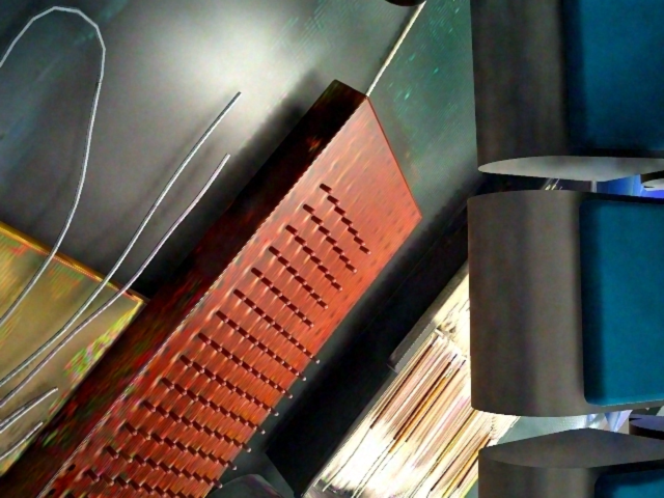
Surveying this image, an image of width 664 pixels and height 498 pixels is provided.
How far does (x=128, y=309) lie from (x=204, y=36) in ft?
0.23

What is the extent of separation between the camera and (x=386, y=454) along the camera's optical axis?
1.208ft

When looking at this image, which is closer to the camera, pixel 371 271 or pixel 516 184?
pixel 371 271

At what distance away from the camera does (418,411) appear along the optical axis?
0.37 metres

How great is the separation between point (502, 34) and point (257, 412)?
179 millimetres

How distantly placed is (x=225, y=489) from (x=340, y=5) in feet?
0.63

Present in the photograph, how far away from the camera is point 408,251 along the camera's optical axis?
0.32 m

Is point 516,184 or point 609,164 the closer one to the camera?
point 609,164

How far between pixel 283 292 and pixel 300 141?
46 mm

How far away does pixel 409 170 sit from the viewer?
0.916 feet

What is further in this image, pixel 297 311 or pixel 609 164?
pixel 297 311

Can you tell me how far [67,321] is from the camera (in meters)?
0.17

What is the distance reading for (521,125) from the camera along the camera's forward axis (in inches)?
3.57

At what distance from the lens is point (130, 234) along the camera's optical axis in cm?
18.5

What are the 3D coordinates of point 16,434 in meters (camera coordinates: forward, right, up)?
(0.181, -0.077, -0.045)

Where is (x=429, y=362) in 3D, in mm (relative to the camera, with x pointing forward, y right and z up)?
(353, 46, -54)

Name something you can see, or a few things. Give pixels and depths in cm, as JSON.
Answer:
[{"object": "black tray", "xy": [341, 418], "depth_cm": 30.4}, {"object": "thin straight rod", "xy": [383, 67], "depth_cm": 22.7}, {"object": "thin wire", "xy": [162, 193], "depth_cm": 18.1}, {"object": "red perforated board", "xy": [206, 322], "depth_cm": 19.6}]

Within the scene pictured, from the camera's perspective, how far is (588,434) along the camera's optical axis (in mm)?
101
